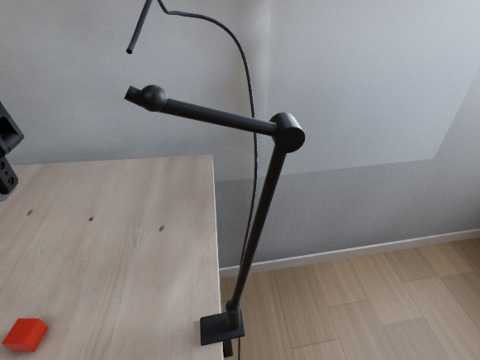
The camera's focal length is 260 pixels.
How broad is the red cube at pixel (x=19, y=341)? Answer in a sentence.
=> The red cube at pixel (x=19, y=341) is approximately 4.2 cm in width.
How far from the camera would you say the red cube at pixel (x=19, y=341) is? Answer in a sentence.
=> Along the camera's viewing axis, the red cube at pixel (x=19, y=341) is 34.4 cm out.
